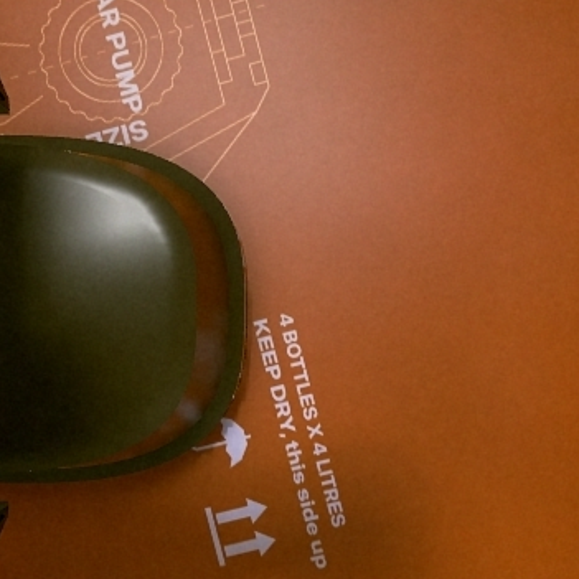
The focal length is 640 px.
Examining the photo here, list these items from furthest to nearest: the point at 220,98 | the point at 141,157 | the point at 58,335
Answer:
the point at 220,98, the point at 141,157, the point at 58,335

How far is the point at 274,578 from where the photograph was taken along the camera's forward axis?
239mm

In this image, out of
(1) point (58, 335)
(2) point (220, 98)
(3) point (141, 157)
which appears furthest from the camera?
(2) point (220, 98)

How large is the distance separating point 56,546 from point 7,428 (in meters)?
0.081

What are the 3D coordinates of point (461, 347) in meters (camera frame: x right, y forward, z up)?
(0.064, 0.245, -0.022)

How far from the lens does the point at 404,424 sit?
0.798 ft

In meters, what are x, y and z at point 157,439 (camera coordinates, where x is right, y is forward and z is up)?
(-0.043, 0.202, -0.049)

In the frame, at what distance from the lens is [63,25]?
0.247 m

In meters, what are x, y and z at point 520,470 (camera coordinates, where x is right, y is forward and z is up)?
(0.086, 0.243, -0.068)

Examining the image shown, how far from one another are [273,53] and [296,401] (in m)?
0.132

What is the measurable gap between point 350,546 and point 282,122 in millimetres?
163

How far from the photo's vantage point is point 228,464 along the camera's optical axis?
241 millimetres

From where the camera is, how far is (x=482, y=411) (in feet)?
0.801

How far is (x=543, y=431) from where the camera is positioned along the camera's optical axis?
24.4 centimetres

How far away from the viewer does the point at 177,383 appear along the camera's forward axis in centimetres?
18.8

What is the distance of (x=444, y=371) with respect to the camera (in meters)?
0.244

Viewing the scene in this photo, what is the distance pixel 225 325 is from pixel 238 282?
0.054ft

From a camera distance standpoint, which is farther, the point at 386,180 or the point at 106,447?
the point at 386,180

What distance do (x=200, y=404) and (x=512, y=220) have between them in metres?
0.135

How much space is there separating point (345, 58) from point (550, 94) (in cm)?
7.7

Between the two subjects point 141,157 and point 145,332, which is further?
point 141,157

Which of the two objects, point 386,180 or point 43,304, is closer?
point 43,304

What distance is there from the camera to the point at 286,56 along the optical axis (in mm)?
248
